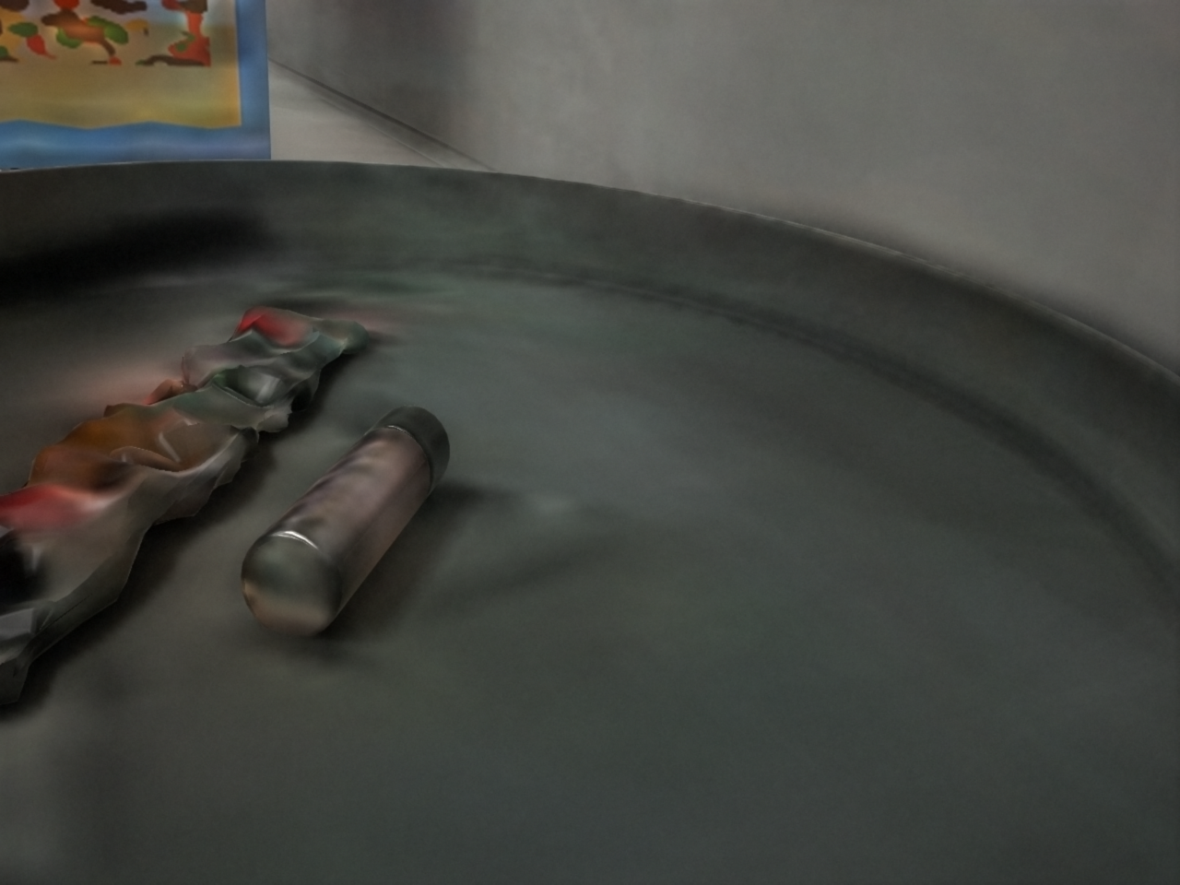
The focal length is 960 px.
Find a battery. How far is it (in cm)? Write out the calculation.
Pixel: (379, 491)
Opposite edges: (313, 484), (383, 554)
Size in the image = √((383 − 313)² + (554 − 484)²) = 99 px
True size ≈ 1.4 cm
Depth = focal length × true size / size in the image = 960 × 1.4 / 99 = 13.6 cm
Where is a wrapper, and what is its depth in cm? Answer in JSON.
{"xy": [138, 483], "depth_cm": 14.1}
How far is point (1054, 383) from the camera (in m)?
0.19
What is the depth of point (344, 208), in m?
0.26
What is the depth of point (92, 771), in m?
0.10
